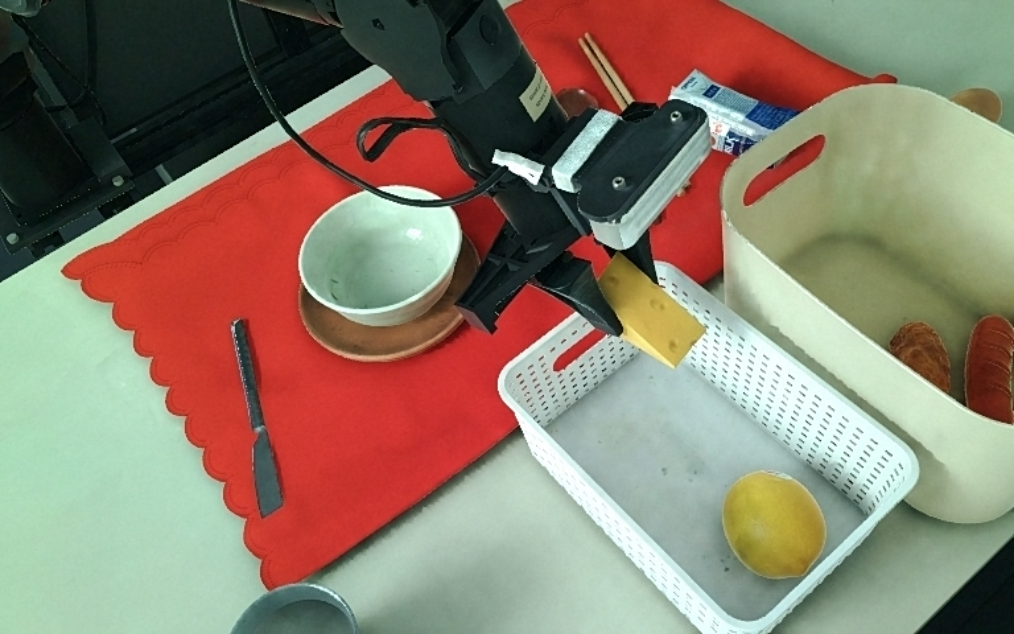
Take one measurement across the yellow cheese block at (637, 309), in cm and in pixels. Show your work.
Physical size: about 7.0 cm
Edges: (599, 276), (687, 353)
Size in the image = sqrt((687 - 599)^2 + (353 - 276)^2) = 117 px
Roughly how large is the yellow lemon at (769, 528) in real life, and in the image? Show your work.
Physical size: about 5.8 cm
Edges: (739, 559), (807, 490)
Size in the image = sqrt((807 - 739)^2 + (559 - 490)^2) = 97 px
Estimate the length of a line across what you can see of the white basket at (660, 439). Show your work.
Physical size: about 15.5 cm
Edges: (606, 532), (785, 352)
Size in the image = sqrt((785 - 606)^2 + (532 - 352)^2) = 254 px
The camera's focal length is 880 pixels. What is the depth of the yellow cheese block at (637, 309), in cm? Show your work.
Distance from the camera = focal length * physical size / size in the image = 880 * 7.0 / 117 = 52.6 cm
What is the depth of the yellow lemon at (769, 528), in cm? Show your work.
Distance from the camera = focal length * physical size / size in the image = 880 * 5.8 / 97 = 52.6 cm
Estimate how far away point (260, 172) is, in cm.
81.6
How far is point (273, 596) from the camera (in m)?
0.502
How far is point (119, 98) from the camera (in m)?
0.952
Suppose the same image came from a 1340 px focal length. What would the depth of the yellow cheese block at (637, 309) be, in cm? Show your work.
Distance from the camera = focal length * physical size / size in the image = 1340 * 7.0 / 117 = 80.2 cm
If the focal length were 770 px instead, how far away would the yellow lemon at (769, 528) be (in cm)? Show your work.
Distance from the camera = focal length * physical size / size in the image = 770 * 5.8 / 97 = 46.0 cm
